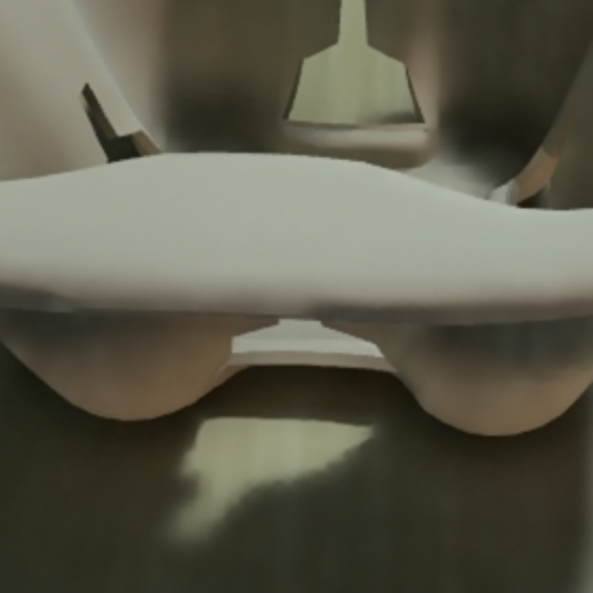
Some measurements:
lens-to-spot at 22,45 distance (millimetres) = 117
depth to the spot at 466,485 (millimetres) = 114
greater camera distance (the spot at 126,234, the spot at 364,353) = spot at 364,353
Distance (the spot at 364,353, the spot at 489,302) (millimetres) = 51
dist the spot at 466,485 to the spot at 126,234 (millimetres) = 56
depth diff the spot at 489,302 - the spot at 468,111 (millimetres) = -87
